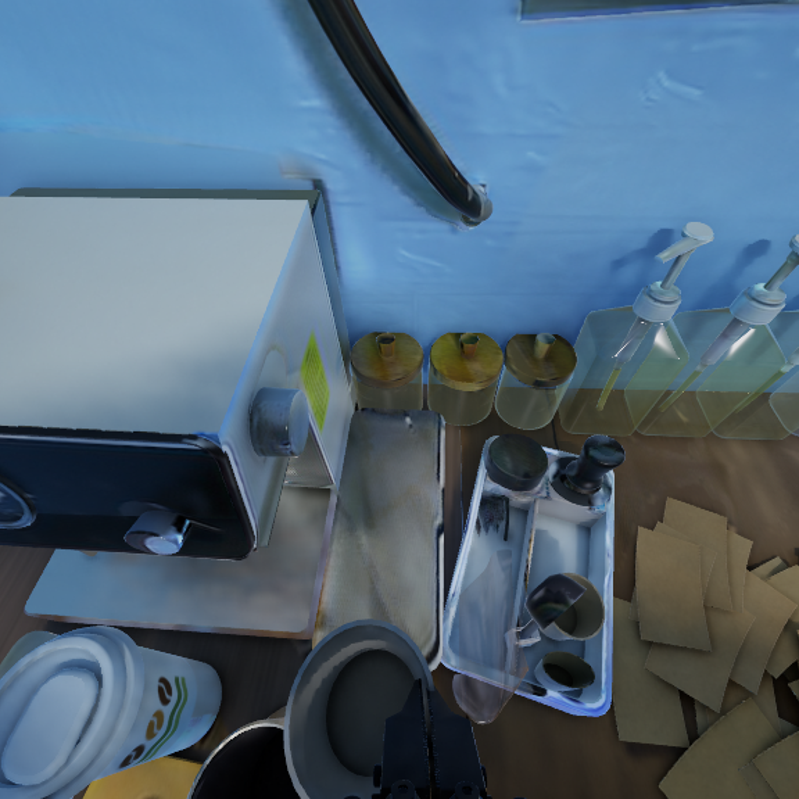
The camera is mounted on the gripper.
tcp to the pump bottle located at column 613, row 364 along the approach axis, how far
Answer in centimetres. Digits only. 25.5
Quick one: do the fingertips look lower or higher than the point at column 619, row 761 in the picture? higher
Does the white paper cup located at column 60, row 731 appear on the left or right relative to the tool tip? left
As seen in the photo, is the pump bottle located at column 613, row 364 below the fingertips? no
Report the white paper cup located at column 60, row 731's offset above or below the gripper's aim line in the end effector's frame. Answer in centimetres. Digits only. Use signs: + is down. 6.7
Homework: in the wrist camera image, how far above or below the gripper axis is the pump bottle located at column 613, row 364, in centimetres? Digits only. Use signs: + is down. -17.4
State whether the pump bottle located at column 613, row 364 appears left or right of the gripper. right
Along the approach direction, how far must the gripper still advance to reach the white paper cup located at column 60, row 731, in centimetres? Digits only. 6.6
